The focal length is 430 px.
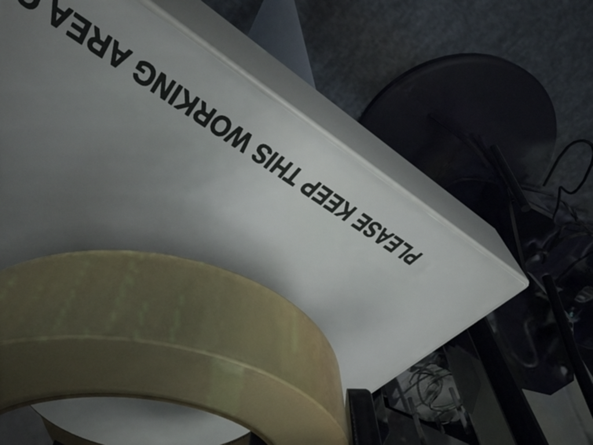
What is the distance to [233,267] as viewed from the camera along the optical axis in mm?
148

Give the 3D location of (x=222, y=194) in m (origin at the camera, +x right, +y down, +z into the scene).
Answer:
(-0.022, -0.008, 0.131)

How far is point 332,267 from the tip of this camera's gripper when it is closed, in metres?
0.05

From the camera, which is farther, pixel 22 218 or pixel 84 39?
pixel 22 218

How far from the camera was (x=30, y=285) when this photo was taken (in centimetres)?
9.1

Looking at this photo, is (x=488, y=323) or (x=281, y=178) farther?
(x=488, y=323)

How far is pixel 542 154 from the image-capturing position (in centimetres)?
91.3

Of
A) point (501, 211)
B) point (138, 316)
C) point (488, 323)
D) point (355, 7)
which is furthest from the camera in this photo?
point (501, 211)

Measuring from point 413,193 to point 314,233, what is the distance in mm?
33

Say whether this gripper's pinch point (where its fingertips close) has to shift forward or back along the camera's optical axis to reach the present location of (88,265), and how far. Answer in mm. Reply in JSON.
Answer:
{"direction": "back", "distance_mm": 35}

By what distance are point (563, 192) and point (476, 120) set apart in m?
0.33

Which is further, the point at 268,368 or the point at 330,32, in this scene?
the point at 330,32

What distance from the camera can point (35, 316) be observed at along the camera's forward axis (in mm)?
83

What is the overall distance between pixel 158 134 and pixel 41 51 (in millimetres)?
33

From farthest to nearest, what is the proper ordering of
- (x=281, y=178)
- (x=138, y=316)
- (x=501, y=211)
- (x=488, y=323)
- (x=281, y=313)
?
1. (x=501, y=211)
2. (x=488, y=323)
3. (x=281, y=178)
4. (x=281, y=313)
5. (x=138, y=316)

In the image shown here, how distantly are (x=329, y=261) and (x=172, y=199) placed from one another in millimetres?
55

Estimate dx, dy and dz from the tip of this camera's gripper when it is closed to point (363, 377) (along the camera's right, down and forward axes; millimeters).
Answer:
(25, 10, 57)

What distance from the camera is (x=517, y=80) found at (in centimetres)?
82.1

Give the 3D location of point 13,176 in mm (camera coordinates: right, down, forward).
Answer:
(-82, -13, 126)

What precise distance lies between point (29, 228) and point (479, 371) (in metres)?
0.92

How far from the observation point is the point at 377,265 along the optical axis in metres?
0.15

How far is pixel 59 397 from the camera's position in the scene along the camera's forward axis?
0.295ft

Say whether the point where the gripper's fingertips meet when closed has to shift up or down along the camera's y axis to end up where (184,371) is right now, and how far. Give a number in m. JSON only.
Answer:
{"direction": "up", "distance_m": 0.026}

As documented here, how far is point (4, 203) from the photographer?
132 millimetres

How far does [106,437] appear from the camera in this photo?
8.30 inches

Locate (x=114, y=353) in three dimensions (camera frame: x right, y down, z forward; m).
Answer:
(-0.035, 0.025, 0.082)
